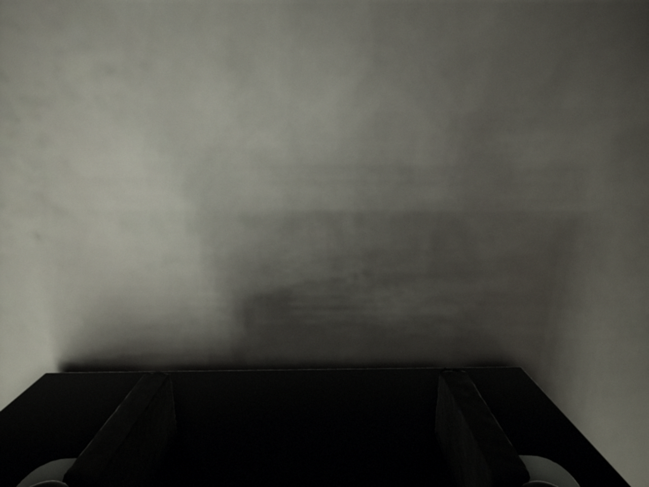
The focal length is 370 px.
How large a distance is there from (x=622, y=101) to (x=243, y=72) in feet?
0.453

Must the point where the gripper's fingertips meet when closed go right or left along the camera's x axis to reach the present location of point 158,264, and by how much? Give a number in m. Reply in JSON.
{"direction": "left", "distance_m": 0.060}

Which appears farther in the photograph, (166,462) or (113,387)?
(113,387)

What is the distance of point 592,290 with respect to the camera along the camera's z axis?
0.512 feet

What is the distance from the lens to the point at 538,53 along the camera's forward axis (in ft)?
0.434

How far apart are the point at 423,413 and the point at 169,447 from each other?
0.084 metres

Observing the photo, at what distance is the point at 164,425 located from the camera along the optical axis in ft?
0.366

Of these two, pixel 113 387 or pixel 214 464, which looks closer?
pixel 214 464

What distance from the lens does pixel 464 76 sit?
13.4cm

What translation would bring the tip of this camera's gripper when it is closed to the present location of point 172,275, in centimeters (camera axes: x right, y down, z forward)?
(-5.5, -3.6, 2.0)

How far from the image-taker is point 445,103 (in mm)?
136

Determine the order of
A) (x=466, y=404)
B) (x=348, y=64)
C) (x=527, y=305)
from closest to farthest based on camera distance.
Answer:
(x=466, y=404)
(x=348, y=64)
(x=527, y=305)

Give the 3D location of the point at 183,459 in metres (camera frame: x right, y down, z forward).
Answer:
(-0.042, 0.065, 0.112)

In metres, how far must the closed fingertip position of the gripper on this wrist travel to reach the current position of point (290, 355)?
0.032

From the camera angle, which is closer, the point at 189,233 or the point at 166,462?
the point at 166,462

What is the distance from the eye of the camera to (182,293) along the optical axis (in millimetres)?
153

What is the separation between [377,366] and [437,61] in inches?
4.84

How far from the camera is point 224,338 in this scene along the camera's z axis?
0.158 metres

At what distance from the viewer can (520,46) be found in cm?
13.2

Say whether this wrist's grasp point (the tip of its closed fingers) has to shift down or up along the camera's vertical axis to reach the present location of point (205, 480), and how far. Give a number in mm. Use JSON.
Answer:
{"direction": "down", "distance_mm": 18}

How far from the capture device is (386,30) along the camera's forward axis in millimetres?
129

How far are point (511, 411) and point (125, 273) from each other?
154 mm

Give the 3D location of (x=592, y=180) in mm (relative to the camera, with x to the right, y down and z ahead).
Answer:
(104, -24, 144)

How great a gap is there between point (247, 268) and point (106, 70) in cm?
8.6

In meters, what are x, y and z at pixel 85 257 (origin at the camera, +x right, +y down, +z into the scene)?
(-0.095, 0.006, 0.148)

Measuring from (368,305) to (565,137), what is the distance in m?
0.098

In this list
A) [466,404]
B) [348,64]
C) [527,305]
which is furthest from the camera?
[527,305]
